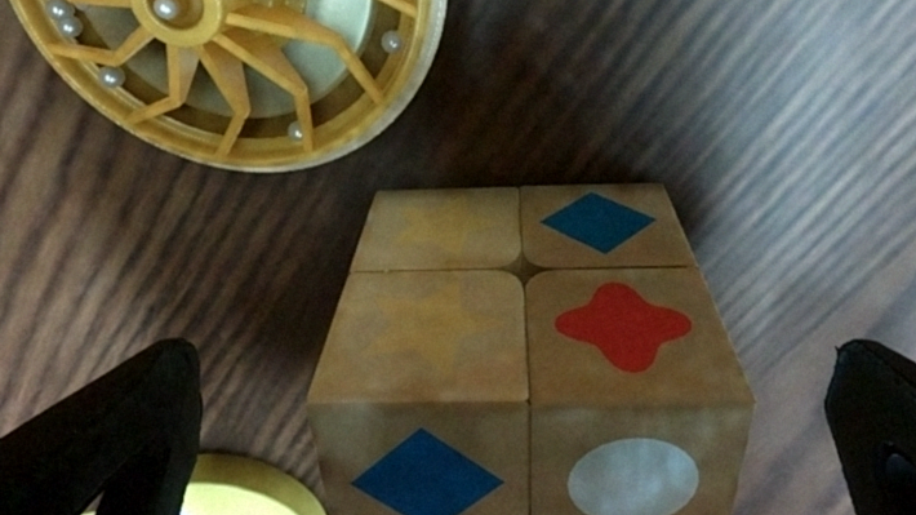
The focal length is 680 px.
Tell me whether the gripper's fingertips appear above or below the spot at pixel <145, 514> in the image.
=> The gripper's fingertips appear above the spot at pixel <145, 514> in the image.
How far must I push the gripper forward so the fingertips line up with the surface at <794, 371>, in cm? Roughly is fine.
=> Roughly 3 cm ahead of the tips.
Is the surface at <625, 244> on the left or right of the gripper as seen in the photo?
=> The surface at <625, 244>? right.
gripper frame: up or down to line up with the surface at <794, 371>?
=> The gripper should go down.
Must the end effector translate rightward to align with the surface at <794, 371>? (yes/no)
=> yes
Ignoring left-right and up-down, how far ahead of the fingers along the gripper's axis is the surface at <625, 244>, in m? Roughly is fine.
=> Around 0.01 m forward.
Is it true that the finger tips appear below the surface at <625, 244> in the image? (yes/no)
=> Yes.
